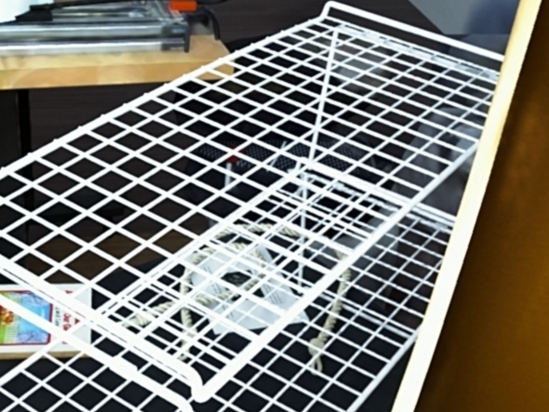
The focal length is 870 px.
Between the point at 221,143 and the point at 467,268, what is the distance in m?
1.154

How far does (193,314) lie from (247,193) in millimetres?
398

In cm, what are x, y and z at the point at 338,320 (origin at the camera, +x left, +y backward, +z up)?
(-8.1, -113.0, -14.7)

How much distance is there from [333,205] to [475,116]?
65.7 cm

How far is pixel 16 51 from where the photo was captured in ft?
3.484

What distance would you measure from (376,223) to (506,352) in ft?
3.795

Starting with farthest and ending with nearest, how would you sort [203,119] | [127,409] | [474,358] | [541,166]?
[127,409] → [203,119] → [474,358] → [541,166]

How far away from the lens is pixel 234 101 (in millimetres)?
1521

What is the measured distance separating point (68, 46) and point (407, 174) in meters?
1.205

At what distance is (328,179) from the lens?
4.788ft

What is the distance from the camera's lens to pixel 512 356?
0.383m

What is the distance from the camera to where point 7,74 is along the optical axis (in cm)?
103.8

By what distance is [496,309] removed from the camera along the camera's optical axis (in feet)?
1.239

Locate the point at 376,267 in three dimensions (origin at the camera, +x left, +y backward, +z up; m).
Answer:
(-0.180, -1.575, -0.110)

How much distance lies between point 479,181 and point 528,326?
0.226 feet

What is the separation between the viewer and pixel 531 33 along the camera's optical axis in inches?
13.03

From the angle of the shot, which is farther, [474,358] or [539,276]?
[474,358]

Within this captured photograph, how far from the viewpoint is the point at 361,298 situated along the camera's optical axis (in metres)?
1.176

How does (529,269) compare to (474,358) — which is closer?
(529,269)

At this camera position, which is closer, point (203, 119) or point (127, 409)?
point (203, 119)

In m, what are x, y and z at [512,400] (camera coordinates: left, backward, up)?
(-0.103, -0.391, -0.085)

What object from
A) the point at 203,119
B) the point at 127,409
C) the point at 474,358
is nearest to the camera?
the point at 474,358

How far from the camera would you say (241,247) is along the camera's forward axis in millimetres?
1230
